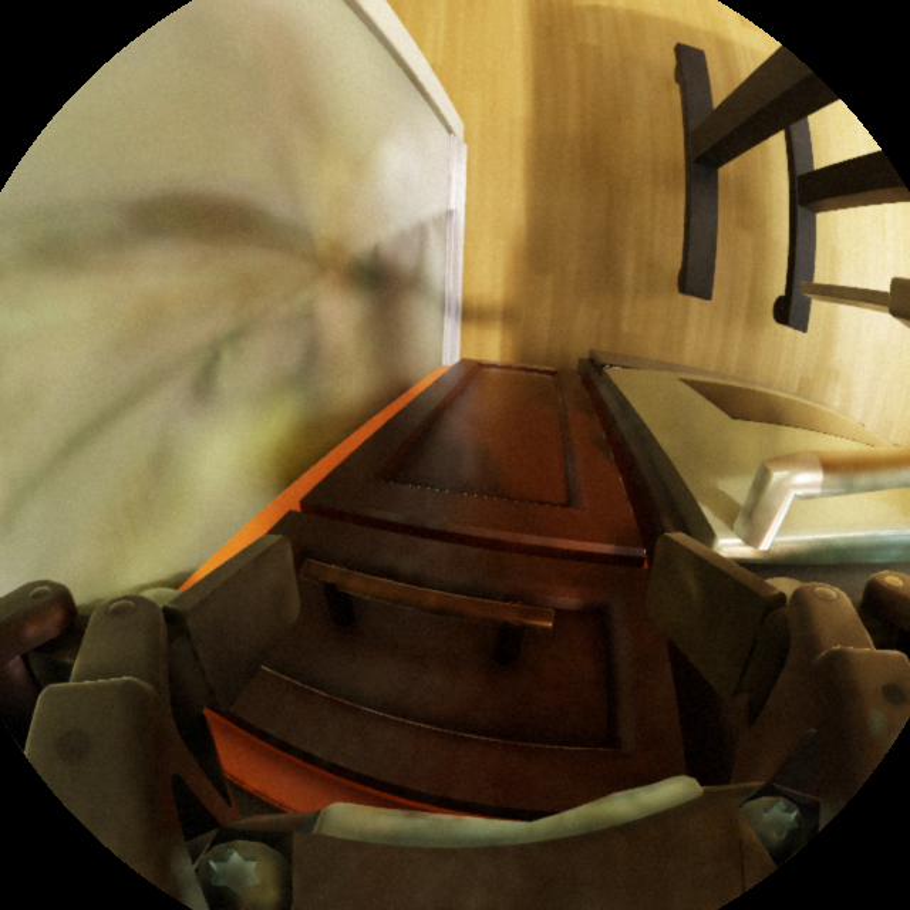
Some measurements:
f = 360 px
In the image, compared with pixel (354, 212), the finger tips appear lower.
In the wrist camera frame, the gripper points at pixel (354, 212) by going up.
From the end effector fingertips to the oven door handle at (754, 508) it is 7 inches.
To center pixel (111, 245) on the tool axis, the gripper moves 7 inches to the left and 5 inches up.
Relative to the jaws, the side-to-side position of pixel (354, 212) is 5 inches to the left.
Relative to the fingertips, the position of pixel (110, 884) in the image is lower.
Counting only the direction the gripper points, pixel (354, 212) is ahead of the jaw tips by 11 inches.
